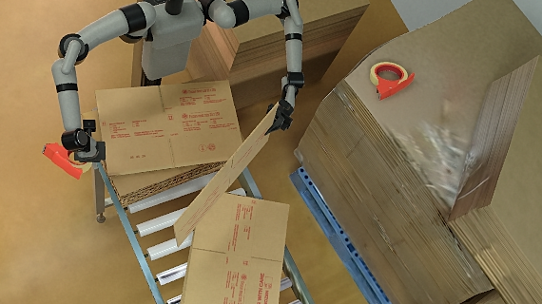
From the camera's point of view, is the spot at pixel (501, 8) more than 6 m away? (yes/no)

No

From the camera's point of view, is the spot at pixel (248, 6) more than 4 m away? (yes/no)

No

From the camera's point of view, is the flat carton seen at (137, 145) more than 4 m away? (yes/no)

No

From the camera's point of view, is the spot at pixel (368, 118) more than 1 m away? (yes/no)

Yes

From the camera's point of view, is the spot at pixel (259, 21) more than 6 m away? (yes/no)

No

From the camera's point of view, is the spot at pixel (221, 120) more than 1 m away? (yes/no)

Yes

